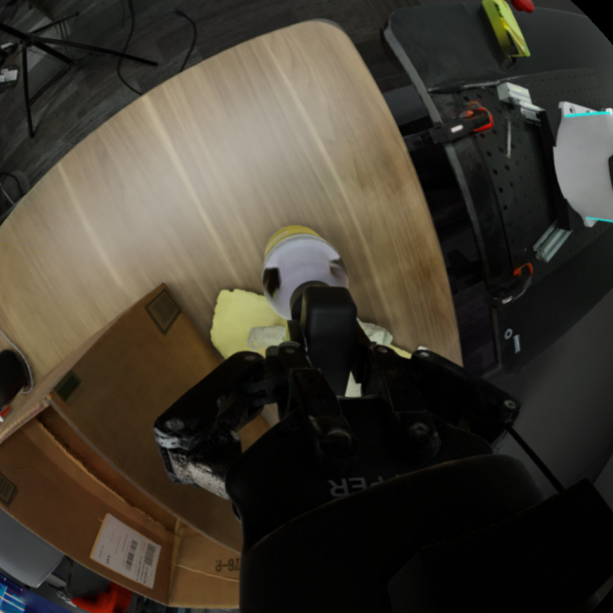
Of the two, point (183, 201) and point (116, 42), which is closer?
point (183, 201)

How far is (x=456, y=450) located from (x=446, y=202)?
48.33 inches

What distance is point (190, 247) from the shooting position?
35.6 cm

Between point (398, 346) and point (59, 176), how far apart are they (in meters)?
0.575

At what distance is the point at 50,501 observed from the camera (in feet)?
0.881

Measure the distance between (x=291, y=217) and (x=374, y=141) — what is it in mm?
150

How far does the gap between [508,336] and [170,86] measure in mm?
611

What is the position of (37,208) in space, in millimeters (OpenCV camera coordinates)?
(-397, -154, 293)

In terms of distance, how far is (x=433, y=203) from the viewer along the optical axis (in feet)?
3.521

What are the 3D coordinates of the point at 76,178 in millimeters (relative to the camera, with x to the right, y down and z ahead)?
(-311, -182, 294)

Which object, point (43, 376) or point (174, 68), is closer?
point (43, 376)

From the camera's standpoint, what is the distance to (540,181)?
0.318 m

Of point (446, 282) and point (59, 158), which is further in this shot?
point (59, 158)

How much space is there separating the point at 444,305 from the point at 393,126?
27.3 cm

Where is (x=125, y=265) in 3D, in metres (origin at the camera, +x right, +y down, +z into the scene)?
(-0.246, -0.059, 0.350)

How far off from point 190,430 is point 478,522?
0.075 meters

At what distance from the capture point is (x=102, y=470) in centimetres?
40.6

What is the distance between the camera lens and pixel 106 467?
1.379ft

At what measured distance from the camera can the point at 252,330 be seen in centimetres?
39.4

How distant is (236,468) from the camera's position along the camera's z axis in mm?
68

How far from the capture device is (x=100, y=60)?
67.5 cm

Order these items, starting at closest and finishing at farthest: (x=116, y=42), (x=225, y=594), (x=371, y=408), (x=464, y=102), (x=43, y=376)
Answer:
(x=371, y=408) → (x=464, y=102) → (x=225, y=594) → (x=43, y=376) → (x=116, y=42)

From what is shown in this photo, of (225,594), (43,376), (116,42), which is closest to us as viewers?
(225,594)
